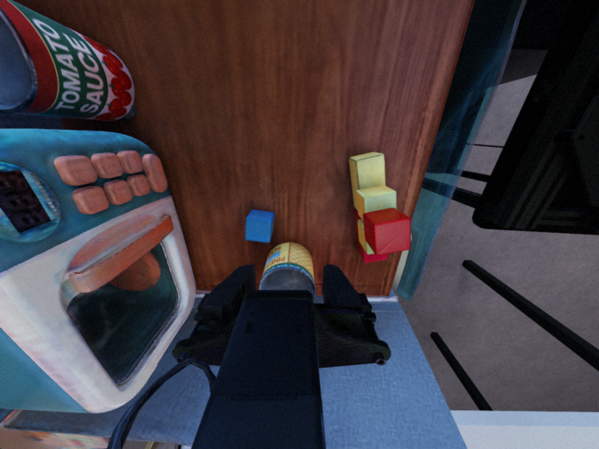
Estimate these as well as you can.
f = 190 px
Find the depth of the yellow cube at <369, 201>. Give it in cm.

17.3 centimetres

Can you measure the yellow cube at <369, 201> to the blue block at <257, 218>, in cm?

11.9 centimetres

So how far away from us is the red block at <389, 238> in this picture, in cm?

15.5 centimetres

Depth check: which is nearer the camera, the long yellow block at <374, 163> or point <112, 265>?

point <112, 265>

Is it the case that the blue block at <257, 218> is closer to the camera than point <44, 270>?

no

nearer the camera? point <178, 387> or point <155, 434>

point <155, 434>

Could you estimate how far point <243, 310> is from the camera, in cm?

7.0 centimetres

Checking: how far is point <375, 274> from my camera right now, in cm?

27.9 centimetres

